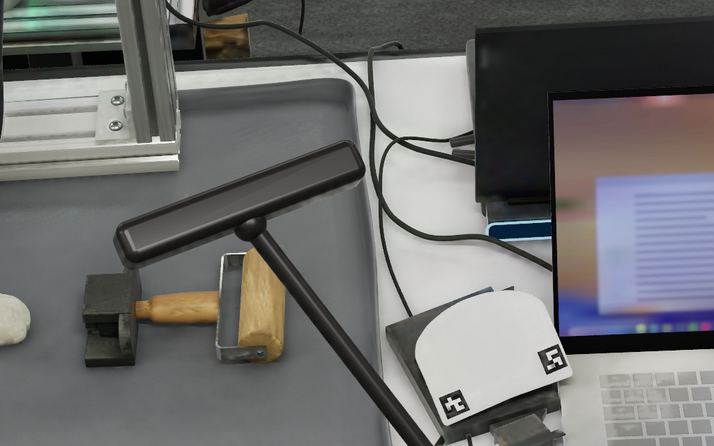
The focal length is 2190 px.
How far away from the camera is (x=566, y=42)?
187.3cm

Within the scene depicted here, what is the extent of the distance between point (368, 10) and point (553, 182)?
6.021 ft

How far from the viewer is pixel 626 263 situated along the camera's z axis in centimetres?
190.7

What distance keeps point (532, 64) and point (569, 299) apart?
20.8 cm

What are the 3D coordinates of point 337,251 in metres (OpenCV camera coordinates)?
(-0.018, 0.027, 2.061)

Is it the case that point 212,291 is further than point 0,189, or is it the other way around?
point 0,189

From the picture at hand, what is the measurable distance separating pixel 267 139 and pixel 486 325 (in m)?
0.416

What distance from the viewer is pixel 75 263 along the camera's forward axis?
6.784 ft

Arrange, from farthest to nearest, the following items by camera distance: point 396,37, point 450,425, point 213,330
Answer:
point 396,37, point 213,330, point 450,425

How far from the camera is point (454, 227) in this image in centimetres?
208.2

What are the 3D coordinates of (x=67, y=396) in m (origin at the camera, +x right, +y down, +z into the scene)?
(-0.256, 0.153, 1.935)

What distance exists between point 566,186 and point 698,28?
0.573 feet

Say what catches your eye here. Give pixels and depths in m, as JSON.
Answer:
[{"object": "long cable", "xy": [420, 233], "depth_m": 2.055}, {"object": "thin cable", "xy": [381, 166], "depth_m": 2.115}]

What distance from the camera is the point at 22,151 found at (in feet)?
7.018

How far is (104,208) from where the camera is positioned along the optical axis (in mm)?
2125

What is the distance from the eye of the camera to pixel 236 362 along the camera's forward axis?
1957 mm

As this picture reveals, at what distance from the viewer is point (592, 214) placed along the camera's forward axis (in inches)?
74.67

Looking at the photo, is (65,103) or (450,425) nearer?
(450,425)
